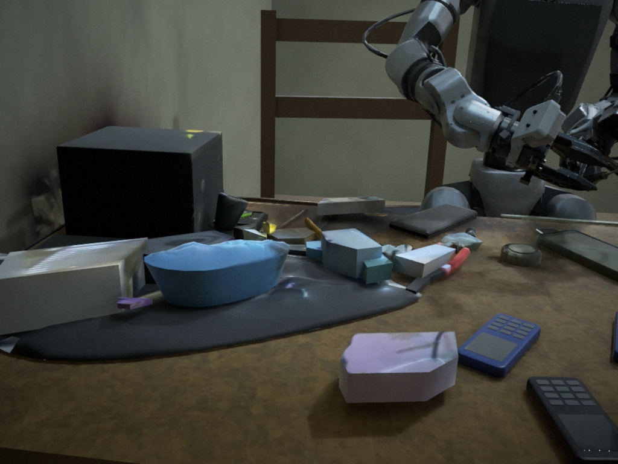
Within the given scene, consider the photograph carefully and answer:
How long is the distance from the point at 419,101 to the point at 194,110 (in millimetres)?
1231

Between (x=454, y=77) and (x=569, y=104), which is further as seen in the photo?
(x=569, y=104)

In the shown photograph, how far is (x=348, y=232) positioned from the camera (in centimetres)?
78.7

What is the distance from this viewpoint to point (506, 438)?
1.588 feet

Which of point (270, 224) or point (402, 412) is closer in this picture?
point (402, 412)

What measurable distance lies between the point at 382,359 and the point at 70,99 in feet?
2.92

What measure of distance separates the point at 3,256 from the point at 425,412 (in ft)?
1.70

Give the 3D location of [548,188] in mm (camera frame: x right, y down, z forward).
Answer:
(465, -84, 1167)

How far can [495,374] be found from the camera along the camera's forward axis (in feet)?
1.85

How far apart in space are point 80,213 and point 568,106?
2.711 feet

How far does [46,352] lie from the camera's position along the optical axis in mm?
578

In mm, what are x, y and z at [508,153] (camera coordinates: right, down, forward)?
(259, -102, 783)

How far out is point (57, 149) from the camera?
842 millimetres

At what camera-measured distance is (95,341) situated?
0.59 meters

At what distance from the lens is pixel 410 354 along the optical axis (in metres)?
0.52

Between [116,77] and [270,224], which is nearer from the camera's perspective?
[270,224]

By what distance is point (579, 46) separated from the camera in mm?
980
